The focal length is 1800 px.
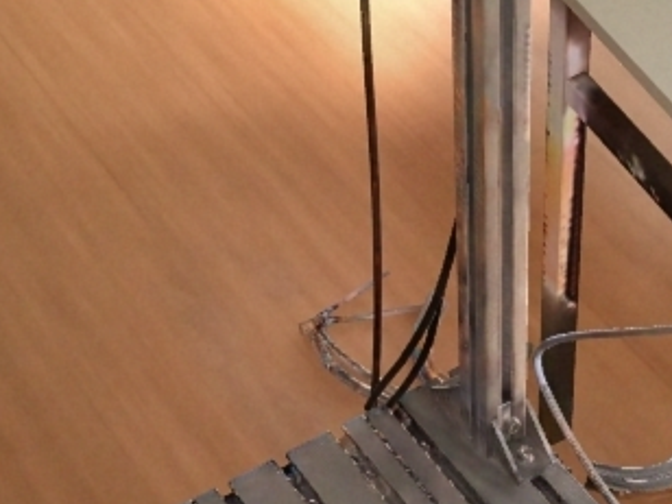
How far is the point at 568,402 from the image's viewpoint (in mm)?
2013

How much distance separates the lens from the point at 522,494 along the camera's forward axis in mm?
1079

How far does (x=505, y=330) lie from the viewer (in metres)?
1.046

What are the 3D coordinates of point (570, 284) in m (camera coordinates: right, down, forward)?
(0.246, 0.035, 1.880)

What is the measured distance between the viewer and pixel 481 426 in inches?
42.74

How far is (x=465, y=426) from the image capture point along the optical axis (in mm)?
1108

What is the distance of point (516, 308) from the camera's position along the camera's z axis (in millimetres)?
1026

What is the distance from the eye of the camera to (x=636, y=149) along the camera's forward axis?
160.0 centimetres

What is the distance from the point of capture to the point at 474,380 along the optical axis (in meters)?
1.083

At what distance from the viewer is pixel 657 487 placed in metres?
1.970
